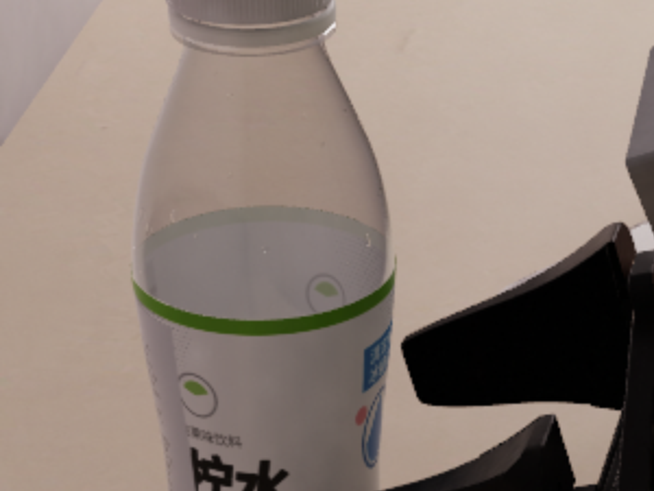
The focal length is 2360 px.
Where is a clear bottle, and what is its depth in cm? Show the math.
Position in the image: (280, 193)
Endpoints: (150, 380), (387, 371)
Size in pixels = sqrt((387 - 150)^2 + (380 - 371)^2) = 237 px
Real size ≈ 6.1 cm
Distance from the camera = focal length * real size / size in pixels = 2360 * 6.1 / 237 = 60.7 cm
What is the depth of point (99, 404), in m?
0.826
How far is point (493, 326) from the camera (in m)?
0.674
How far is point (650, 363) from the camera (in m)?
0.584
